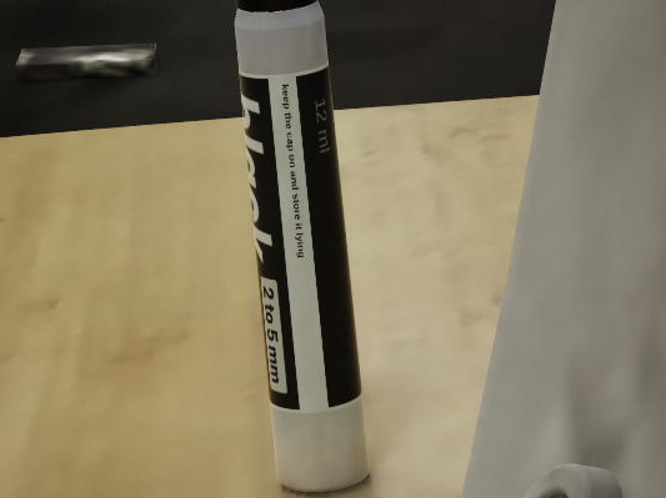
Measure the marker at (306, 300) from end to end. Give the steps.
Actual size ≈ 9.2 cm
Opposite edges: (278, 11), (325, 490)
Apparent size = sqrt((325 - 278)^2 + (490 - 11)^2) = 481 px
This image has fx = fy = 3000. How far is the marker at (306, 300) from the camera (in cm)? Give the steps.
Depth = focal length * actual size / apparent size = 3000 * 9.2 / 481 = 57.4 cm
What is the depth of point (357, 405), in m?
0.568
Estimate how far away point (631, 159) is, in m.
0.242
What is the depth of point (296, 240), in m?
0.554
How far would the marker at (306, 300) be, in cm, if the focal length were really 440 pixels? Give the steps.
Depth = focal length * actual size / apparent size = 440 * 9.2 / 481 = 8.4 cm
